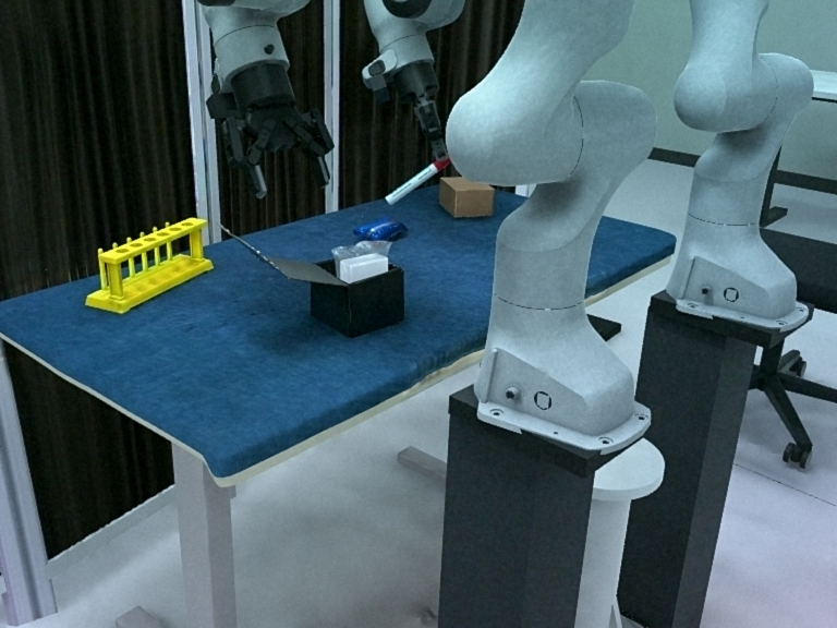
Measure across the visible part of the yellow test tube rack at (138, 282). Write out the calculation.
Physical size ≈ 9.3 cm
Opposite edges: (136, 240), (158, 294)
Apparent size = √((158 − 136)² + (294 − 240)²) = 58 px
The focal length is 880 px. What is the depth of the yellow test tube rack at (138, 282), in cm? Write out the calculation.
Depth = focal length × physical size / apparent size = 880 × 9.3 / 58 = 141.1 cm
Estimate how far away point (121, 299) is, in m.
1.358
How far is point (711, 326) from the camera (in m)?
1.378
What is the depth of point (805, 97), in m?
1.341
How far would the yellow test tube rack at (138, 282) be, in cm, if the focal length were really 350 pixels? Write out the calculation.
Depth = focal length × physical size / apparent size = 350 × 9.3 / 58 = 56.1 cm
